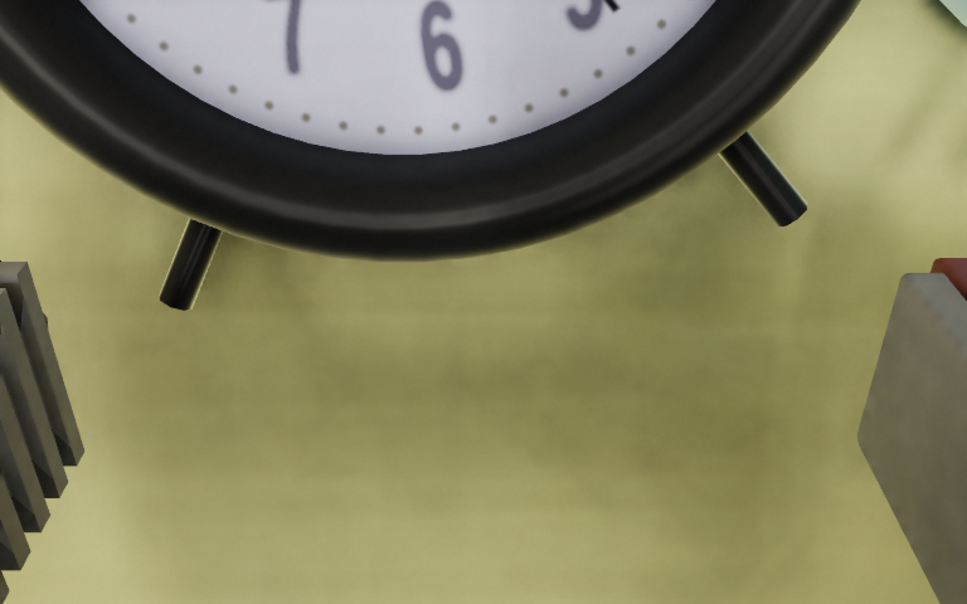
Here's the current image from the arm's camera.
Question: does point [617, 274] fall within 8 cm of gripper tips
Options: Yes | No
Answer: Yes

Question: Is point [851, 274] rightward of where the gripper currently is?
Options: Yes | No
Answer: Yes

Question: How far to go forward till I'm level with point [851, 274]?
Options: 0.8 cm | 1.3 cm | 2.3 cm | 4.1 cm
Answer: 4.1 cm

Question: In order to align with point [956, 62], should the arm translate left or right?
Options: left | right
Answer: right

